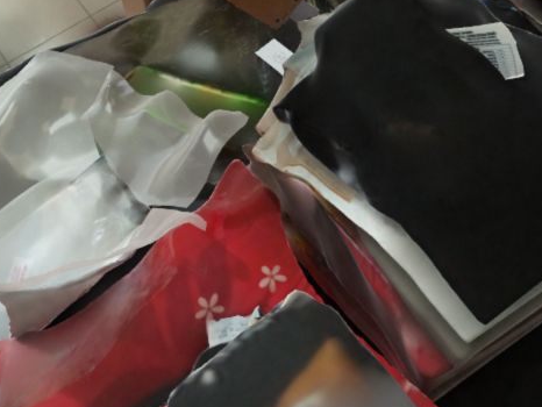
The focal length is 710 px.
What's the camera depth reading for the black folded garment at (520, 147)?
0.590 m

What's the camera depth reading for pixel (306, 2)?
0.752 m

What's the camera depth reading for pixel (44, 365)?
0.663 m

